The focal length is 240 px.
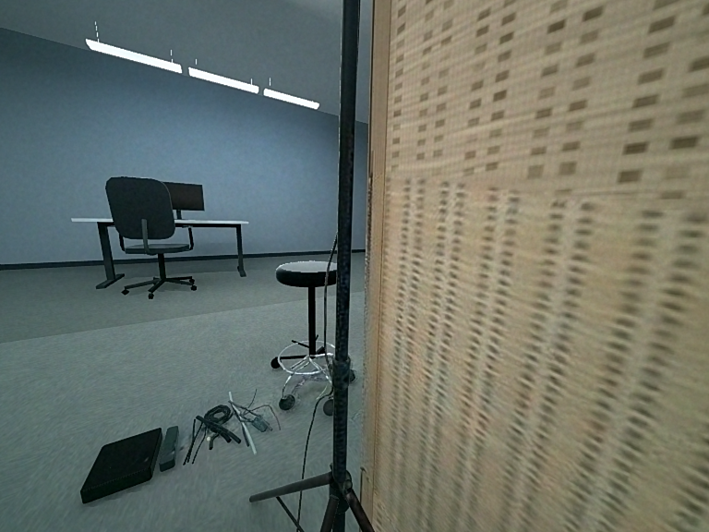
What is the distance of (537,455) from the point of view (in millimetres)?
256

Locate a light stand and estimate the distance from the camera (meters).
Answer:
(344, 496), 0.368 meters

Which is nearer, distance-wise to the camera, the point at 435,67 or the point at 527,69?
the point at 527,69

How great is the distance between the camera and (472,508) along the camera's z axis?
0.316 meters

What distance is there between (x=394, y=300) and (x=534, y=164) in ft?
0.755

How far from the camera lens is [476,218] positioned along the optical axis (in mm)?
270

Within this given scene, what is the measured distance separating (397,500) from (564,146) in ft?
1.831

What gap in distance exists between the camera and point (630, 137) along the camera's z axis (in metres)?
0.187

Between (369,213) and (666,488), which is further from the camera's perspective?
(369,213)

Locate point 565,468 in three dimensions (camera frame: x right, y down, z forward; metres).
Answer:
(0.213, 0.205, 0.241)

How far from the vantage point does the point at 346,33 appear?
26.8 centimetres

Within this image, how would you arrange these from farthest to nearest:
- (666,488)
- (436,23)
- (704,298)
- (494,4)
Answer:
(436,23)
(494,4)
(666,488)
(704,298)

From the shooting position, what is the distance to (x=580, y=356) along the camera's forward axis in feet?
0.731

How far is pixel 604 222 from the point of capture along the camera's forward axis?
0.663 ft

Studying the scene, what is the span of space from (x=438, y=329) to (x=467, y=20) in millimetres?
352

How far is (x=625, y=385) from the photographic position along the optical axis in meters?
0.205

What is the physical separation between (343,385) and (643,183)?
0.381 meters

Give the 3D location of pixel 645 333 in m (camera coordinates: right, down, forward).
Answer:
(0.236, 0.055, 0.193)

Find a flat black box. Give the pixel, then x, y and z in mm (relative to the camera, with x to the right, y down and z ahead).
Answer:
(121, 464), at (-699, 594, 714)

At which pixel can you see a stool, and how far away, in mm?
(309,276), 897 mm
